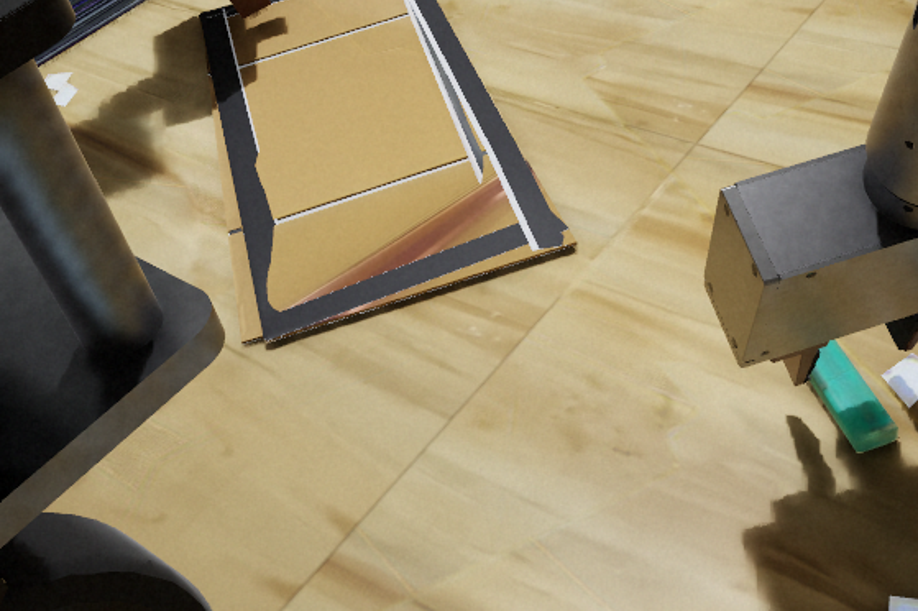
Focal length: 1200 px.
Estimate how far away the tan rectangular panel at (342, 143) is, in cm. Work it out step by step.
True size ≈ 19.1 cm
Edge pixels: (231, 179), (490, 97)
Size in pixels = √((490 − 231)² + (179 − 97)²) = 272 px
Depth = focal length × true size ÷ size in pixels = 1200 × 19.1 ÷ 272 = 84.3 cm
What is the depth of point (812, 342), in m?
0.508
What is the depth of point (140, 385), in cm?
27.4
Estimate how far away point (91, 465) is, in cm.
27.0
